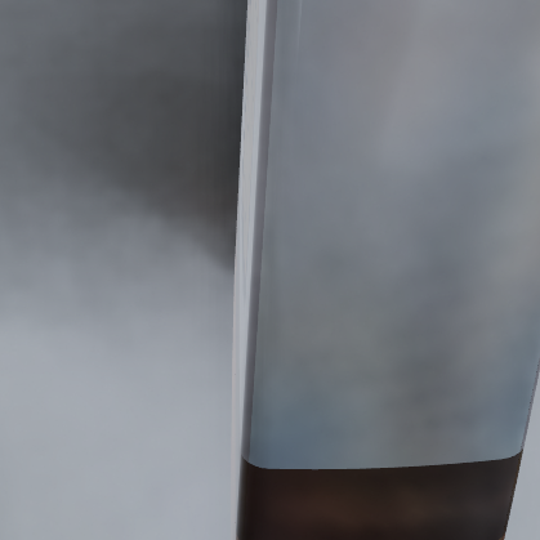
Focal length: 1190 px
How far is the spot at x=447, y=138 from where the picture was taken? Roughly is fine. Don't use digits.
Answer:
Six centimetres.
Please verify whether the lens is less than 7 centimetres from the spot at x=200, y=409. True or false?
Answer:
False.
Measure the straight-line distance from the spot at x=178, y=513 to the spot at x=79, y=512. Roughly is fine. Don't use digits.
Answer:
One centimetre.
